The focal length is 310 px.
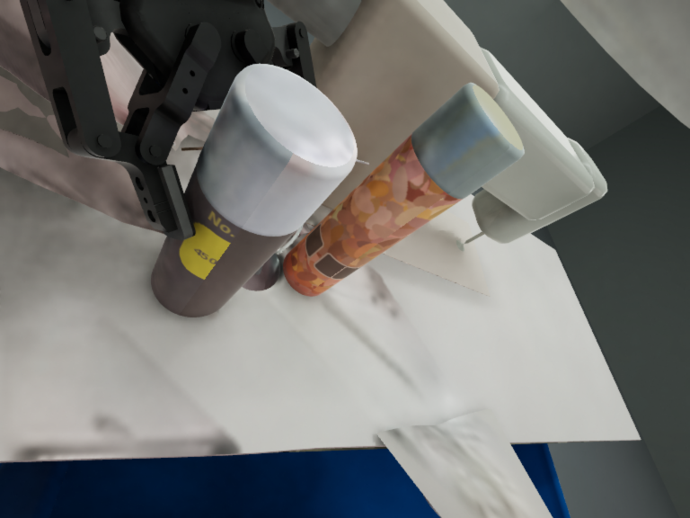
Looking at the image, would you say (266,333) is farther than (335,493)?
No

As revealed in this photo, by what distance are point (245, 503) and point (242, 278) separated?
1.568ft

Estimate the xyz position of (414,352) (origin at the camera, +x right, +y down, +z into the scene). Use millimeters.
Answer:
(91, 121, 405)

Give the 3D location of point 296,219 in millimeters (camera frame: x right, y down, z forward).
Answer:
(-25, -20, 162)

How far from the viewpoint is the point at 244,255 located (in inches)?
7.15

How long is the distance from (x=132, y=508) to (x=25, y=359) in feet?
1.202

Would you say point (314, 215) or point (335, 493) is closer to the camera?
point (314, 215)

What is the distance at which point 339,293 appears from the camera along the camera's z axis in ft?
1.220

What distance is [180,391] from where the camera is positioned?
0.767 feet

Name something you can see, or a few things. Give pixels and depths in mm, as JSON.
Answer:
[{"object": "brown-grey spray can", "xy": [235, 254], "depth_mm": 180}]

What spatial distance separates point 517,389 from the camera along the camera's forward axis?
1.679 ft

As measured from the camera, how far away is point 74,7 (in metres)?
0.109

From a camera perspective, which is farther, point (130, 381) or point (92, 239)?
point (92, 239)

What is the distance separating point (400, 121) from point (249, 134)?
0.231 meters

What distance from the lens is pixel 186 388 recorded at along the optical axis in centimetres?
23.7

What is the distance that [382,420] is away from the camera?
1.081 feet

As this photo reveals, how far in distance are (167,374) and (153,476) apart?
1.123 ft

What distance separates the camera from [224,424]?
0.241 m
